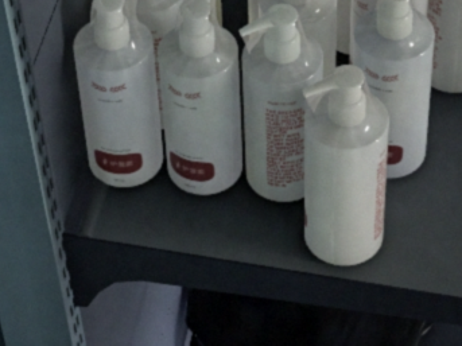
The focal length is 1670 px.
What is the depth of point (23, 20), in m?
1.121
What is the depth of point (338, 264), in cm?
123.7
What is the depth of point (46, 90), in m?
1.200
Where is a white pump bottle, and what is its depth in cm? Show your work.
Location: (338, 234)
Edges: (304, 165), (386, 164)
Size in the image = √((386 − 304)² + (165 − 164)²) = 82 px
Real size ≈ 5.8 cm
Depth = focal length × real size ÷ size in the image = 1670 × 5.8 ÷ 82 = 118.1 cm
